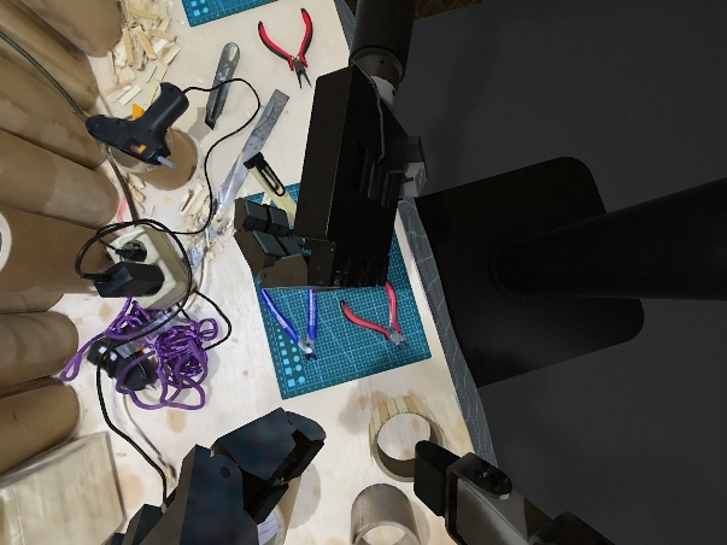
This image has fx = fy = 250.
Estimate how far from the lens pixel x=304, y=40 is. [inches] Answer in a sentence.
In this image, the depth of pixel x=304, y=40 is roughly 15.3 inches.
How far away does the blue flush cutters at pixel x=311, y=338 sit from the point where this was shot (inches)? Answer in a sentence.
The depth of the blue flush cutters at pixel x=311, y=338 is 14.2 inches.
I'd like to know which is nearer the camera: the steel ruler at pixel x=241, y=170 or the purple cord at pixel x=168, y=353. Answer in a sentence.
In the comparison between the steel ruler at pixel x=241, y=170 and the purple cord at pixel x=168, y=353, the closer to the camera is the purple cord.
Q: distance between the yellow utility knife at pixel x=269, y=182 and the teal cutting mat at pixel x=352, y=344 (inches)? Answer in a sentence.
As the crow flies, the yellow utility knife at pixel x=269, y=182 to the teal cutting mat at pixel x=352, y=344 is 9.5 inches.
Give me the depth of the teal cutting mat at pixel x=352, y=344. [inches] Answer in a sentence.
The teal cutting mat at pixel x=352, y=344 appears at a camera distance of 14.5 inches.
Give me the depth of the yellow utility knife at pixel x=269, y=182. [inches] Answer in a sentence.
The camera depth at the yellow utility knife at pixel x=269, y=182 is 10.7 inches.
